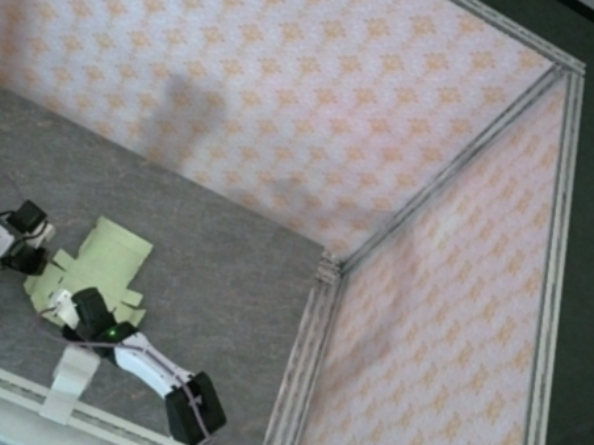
Looking through the camera, the surface at (x=468, y=348) is about 1.48 metres away.
The range from the camera to the surface at (x=141, y=431) is 0.94 metres.
From the lens, the surface at (x=397, y=243) is about 2.13 metres away.
Of the two, the surface at (x=476, y=310) and the surface at (x=187, y=15), the one nearest the camera is the surface at (x=476, y=310).
Of the surface at (x=82, y=172) and the surface at (x=518, y=194), the one in front from the camera's view is the surface at (x=518, y=194).
